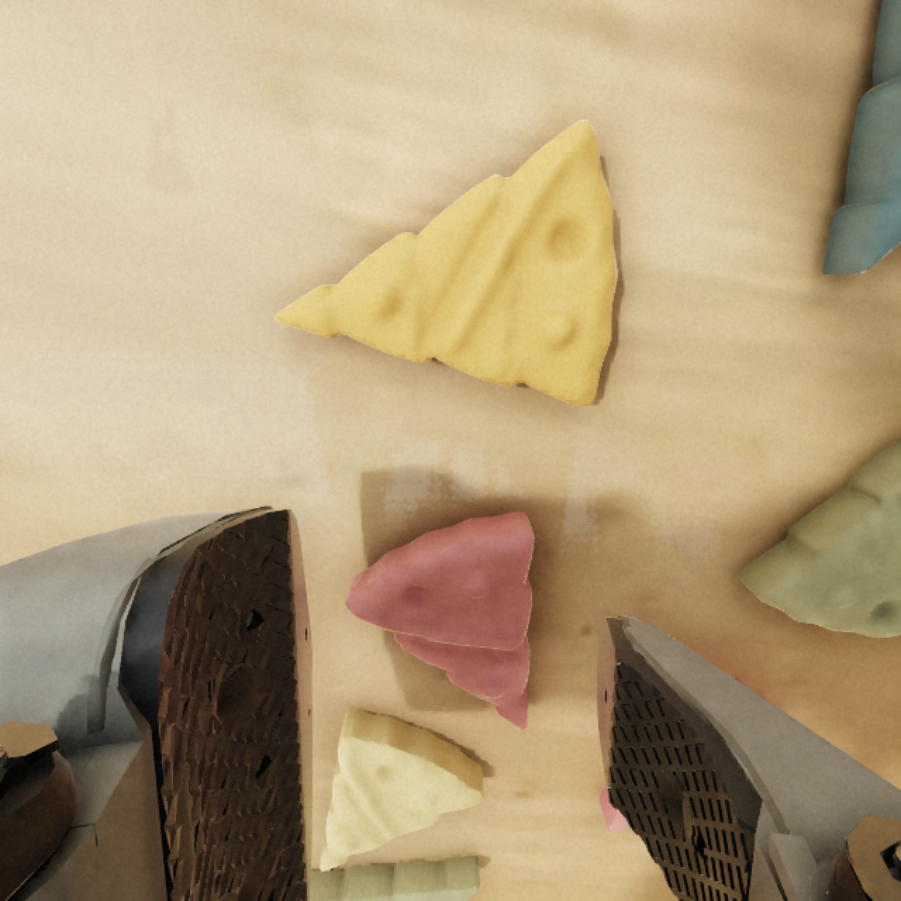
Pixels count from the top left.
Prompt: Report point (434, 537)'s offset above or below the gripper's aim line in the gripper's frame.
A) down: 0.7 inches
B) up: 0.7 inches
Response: B

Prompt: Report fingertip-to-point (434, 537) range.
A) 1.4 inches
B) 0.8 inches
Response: B

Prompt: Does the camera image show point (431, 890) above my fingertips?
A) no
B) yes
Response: A

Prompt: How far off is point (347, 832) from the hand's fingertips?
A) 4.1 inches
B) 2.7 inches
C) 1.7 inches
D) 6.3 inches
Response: B

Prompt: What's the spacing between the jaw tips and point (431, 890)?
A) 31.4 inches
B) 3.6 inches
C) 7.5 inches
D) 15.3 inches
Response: B

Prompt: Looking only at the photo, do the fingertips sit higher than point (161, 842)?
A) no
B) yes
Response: B

